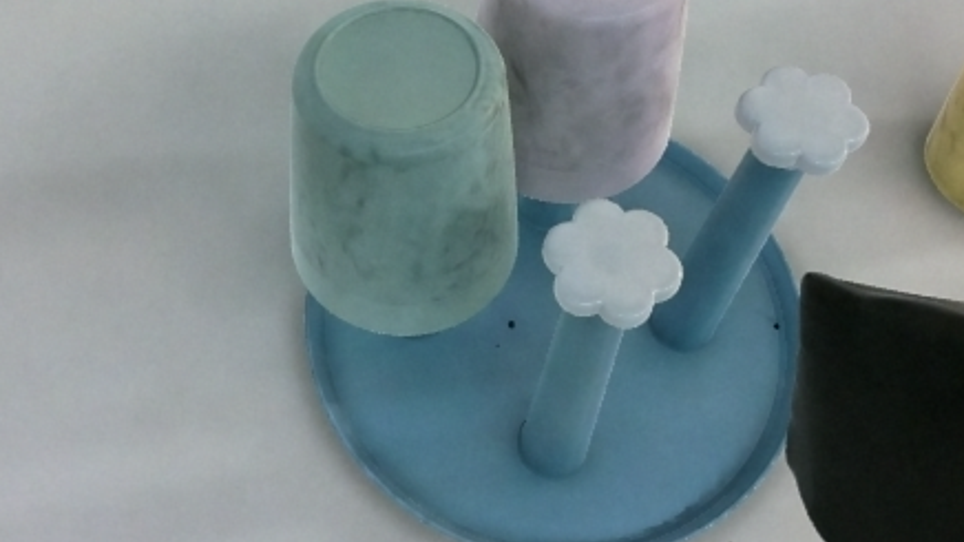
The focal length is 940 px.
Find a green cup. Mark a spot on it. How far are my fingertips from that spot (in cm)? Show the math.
Where the fingertips would meet: pixel (385, 364), depth ~ 10.1 cm
Green cup: pixel (432, 180), depth ~ 23.9 cm
Ahead = object depth - fingertip depth = 23.9 - 10.1 = 13.8 cm
Right of the fingertips ~ 1.1 cm
Down from the fingertips ~ -2.3 cm
Distance = sqrt(ahead**2 + right**2 + down**2) = sqrt(13.8**2 + 1.1**2 + (-2.3)**2) = 14.0 cm
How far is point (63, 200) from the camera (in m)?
0.393
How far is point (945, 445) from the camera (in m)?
0.074
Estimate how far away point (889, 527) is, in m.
0.082
